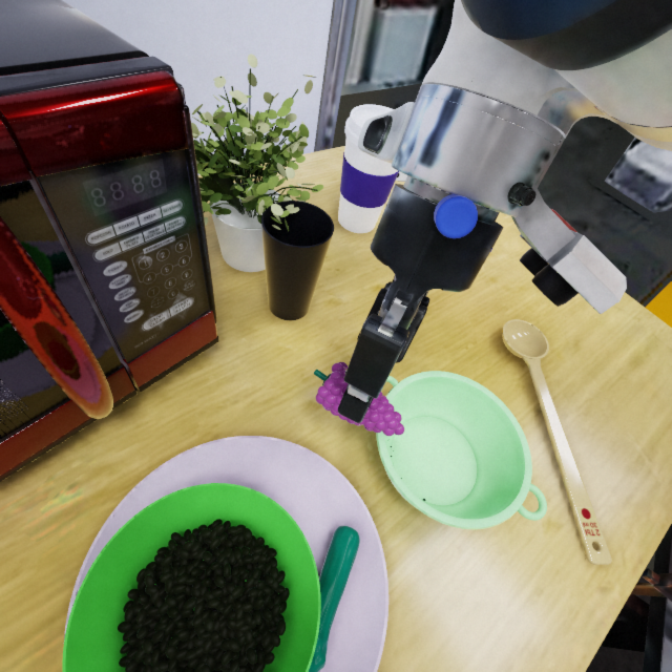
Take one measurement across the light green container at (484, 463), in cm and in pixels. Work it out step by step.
Real span ≈ 15.5 cm
Edge pixels: (445, 371), (470, 528)
Apparent span = √((470 − 445)² + (528 − 371)²) = 159 px
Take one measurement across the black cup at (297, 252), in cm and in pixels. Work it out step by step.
Real span ≈ 14.3 cm
Edge pixels: (297, 200), (297, 318)
Apparent span = 318 − 200 = 118 px
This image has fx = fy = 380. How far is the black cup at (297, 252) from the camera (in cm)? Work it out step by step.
Distance = focal length × real span ÷ apparent span = 380 × 14.3 ÷ 118 = 46.1 cm
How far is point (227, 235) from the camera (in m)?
0.479
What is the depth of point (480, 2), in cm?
11.1
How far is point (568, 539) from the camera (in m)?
0.393
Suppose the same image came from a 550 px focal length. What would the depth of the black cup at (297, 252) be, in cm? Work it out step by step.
Distance = focal length × real span ÷ apparent span = 550 × 14.3 ÷ 118 = 66.7 cm
